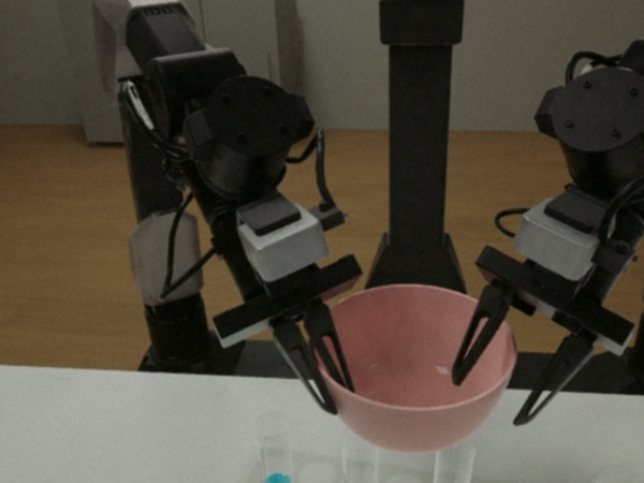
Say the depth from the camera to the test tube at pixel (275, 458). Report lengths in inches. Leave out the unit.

20.7

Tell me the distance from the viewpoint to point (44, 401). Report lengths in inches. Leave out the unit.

29.6

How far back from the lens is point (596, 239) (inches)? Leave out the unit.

13.1

